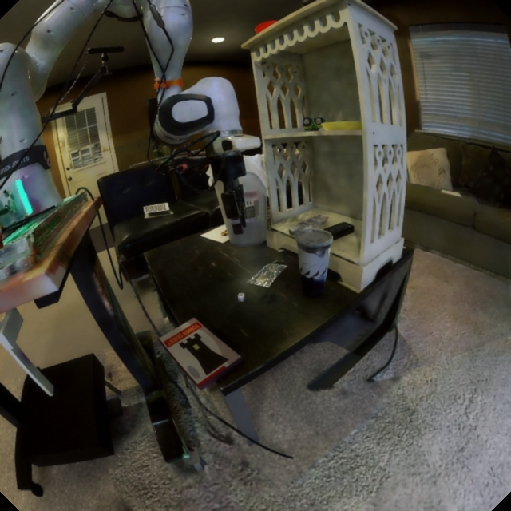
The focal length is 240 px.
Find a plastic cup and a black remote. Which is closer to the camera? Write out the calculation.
Plastic cup: at (312, 267), depth ≈ 54.4 cm
Black remote: at (336, 228), depth ≈ 69.9 cm
Comparison: 54.4 < 69.9
Closer to the camera: plastic cup
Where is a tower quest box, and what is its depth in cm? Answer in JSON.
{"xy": [203, 355], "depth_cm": 44.8}
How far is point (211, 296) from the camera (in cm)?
65.4
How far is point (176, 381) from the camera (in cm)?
82.4
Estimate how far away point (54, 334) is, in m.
1.08
